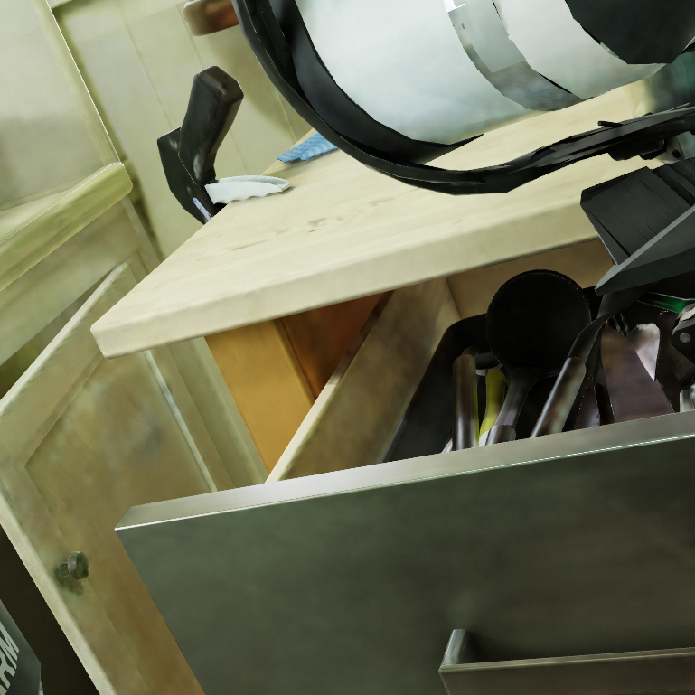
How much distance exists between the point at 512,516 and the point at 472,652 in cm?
8.0

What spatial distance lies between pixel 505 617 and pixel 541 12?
0.878ft

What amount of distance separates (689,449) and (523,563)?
9.3 centimetres

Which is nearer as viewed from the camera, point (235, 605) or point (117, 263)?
point (235, 605)

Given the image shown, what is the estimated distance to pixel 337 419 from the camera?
0.75m

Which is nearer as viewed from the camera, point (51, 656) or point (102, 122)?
point (102, 122)

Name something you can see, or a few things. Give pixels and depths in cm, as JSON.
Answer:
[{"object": "black ladle", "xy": [545, 311], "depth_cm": 87.0}, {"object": "kitchen utensil", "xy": [558, 401], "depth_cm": 74.0}]

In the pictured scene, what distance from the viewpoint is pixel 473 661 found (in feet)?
1.65

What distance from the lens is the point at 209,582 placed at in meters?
0.54

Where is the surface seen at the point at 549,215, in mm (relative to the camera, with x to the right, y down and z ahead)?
(117, -76, 633)

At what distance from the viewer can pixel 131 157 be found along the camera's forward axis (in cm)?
150.5

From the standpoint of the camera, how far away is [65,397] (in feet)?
3.95

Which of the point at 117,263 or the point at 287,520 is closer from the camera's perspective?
the point at 287,520

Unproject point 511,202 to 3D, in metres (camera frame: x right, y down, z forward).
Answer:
(0.099, -0.087, 0.662)

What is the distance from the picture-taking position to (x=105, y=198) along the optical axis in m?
1.42

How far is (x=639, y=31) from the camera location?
0.36 meters

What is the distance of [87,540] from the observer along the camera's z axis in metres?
1.18

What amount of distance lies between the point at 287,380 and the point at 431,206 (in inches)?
6.32
